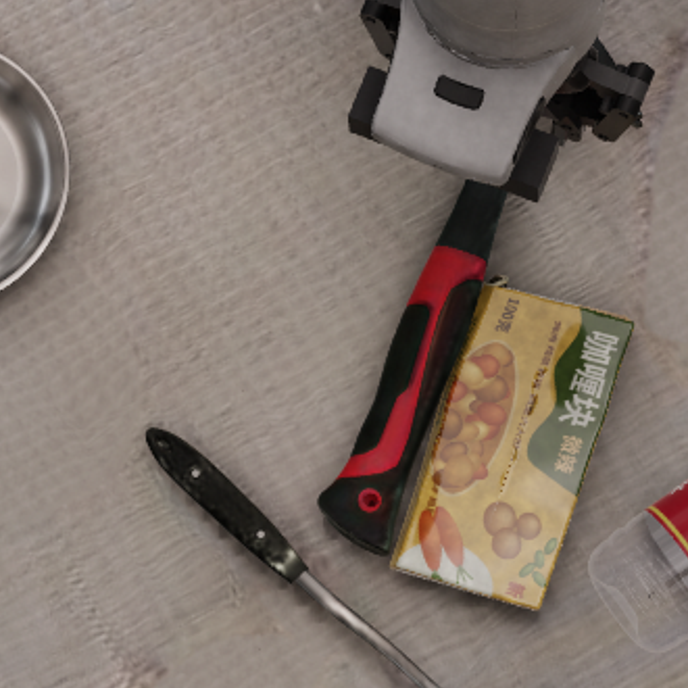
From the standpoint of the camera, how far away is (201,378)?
2.391m

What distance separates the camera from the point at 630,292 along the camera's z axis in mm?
2394

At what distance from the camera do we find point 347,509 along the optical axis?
2350mm

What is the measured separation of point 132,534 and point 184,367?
86 mm

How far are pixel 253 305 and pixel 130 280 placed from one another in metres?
0.061

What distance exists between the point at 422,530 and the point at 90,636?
6.59 inches

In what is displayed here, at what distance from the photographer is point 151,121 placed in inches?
95.31

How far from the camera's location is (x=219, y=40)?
2.429 m

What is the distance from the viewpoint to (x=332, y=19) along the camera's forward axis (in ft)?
7.972

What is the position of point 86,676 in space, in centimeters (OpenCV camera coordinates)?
(-12.3, 15.9, 236.0)

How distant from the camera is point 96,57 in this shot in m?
2.429

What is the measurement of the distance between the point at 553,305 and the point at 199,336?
0.173m

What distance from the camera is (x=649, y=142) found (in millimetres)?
2410

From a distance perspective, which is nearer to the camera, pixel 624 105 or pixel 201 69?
pixel 624 105

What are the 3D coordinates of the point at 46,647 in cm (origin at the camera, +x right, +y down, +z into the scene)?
(-14.3, 14.5, 236.4)
